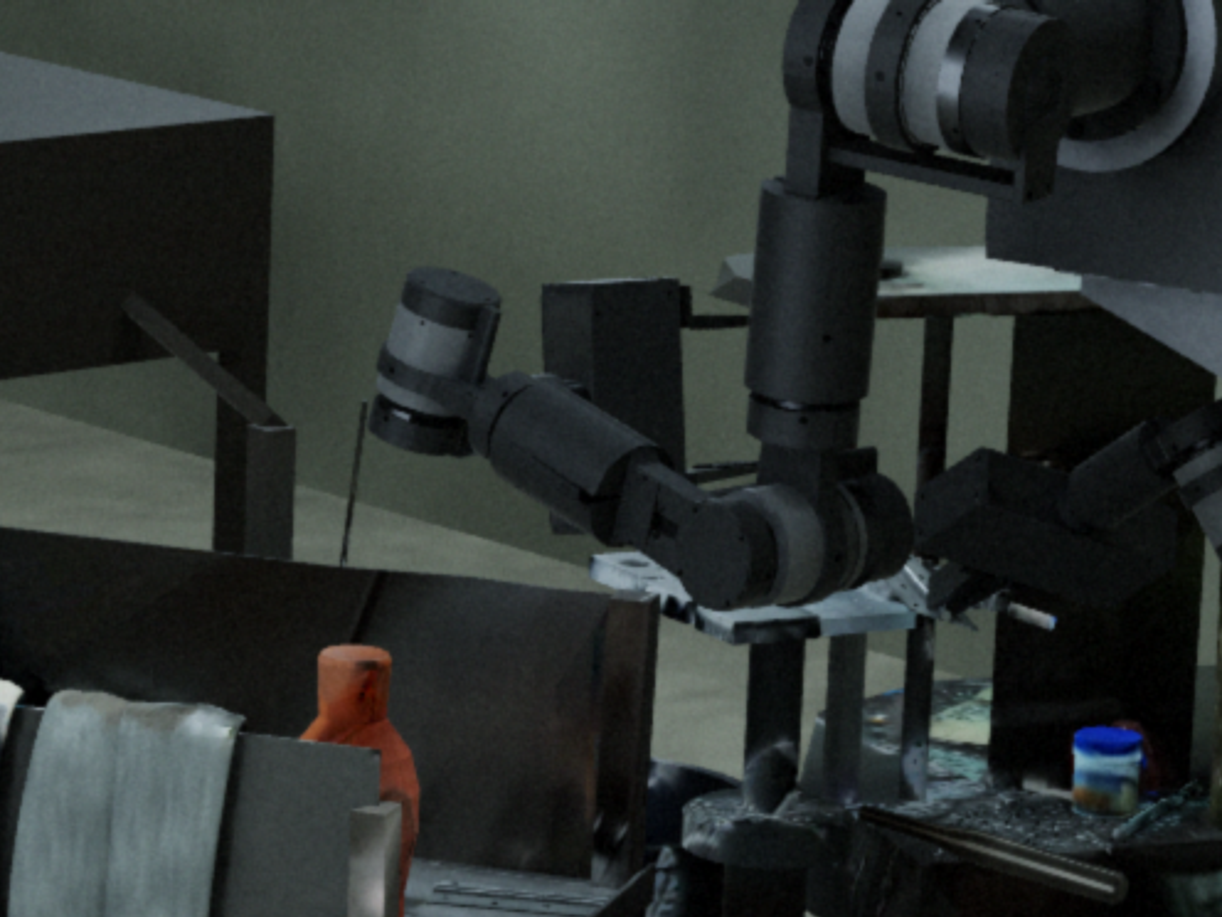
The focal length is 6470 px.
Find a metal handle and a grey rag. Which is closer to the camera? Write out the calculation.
Metal handle: at (1016, 861), depth ≈ 453.7 cm
Grey rag: at (77, 868), depth ≈ 394.5 cm
Comparison: 394.5 < 453.7
Closer to the camera: grey rag
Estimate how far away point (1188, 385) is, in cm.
477.2
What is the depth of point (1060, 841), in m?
4.69
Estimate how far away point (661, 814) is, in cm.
502.0
